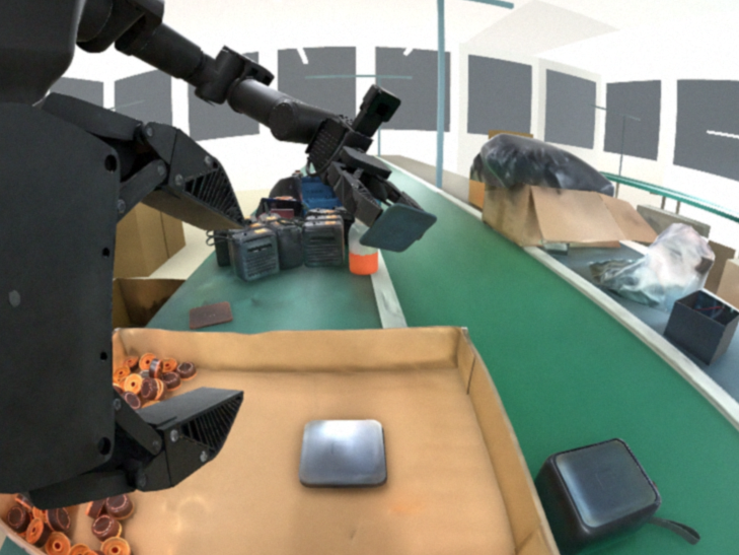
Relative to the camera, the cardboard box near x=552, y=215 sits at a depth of 79.3 centimetres.
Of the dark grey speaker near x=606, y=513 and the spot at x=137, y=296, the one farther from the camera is the spot at x=137, y=296.
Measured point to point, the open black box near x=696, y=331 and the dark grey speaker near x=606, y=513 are 41.6 centimetres apart.
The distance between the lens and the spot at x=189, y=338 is 38.8 centimetres.
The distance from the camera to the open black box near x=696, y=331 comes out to 37.0 centimetres.
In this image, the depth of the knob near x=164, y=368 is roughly 37.8 centimetres.
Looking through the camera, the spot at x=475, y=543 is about 19.8 centimetres away.
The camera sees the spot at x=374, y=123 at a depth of 47.8 centimetres.
